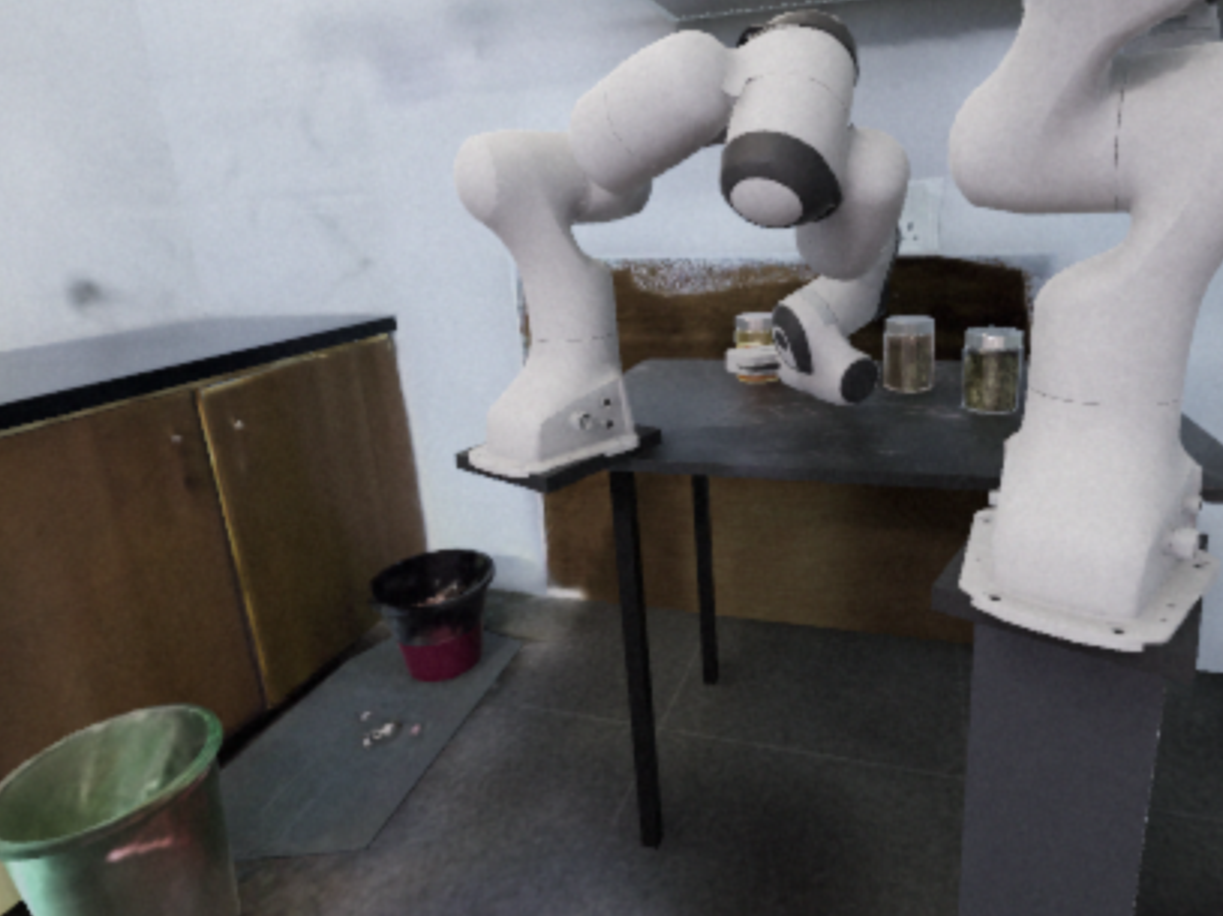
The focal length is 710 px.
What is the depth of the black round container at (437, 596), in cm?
156.8
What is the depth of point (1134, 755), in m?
0.557
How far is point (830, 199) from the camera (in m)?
0.654
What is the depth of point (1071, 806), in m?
0.598
